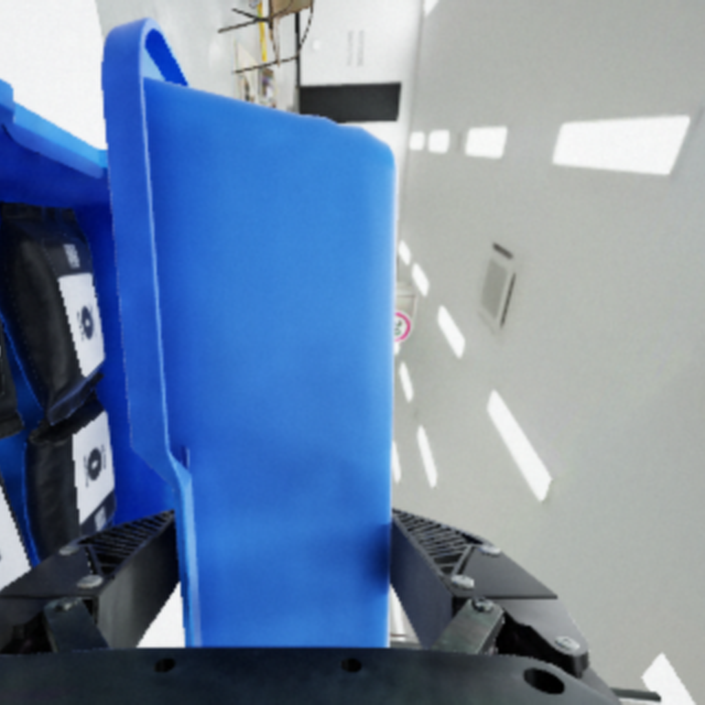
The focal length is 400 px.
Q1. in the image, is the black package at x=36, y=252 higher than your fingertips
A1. Yes.

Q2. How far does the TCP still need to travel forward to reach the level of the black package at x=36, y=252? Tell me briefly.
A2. About 44 millimetres along the axis.

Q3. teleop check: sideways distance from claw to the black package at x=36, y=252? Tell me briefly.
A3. Best guess: 145 millimetres left.

